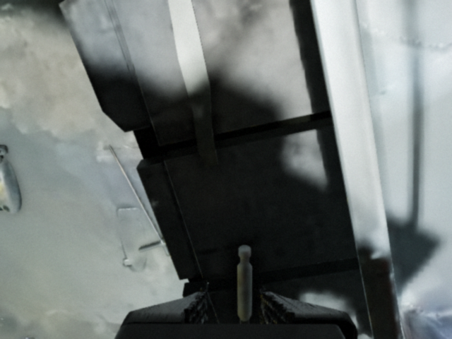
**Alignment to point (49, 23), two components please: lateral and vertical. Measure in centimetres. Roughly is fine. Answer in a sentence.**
Adjust 22 centimeters to the left and 22 centimeters up.

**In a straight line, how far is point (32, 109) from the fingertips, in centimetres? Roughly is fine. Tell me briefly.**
Approximately 42 centimeters.

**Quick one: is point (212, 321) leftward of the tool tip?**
Yep.

